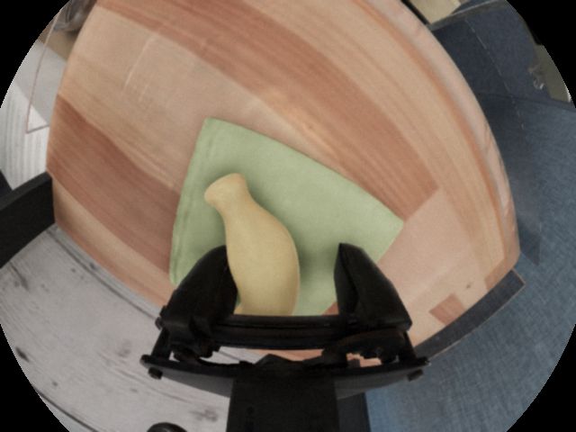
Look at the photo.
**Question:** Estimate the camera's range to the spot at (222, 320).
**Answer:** Around 70 mm.

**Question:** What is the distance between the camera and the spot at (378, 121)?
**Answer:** Around 79 mm.

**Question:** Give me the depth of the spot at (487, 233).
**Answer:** Around 108 mm.

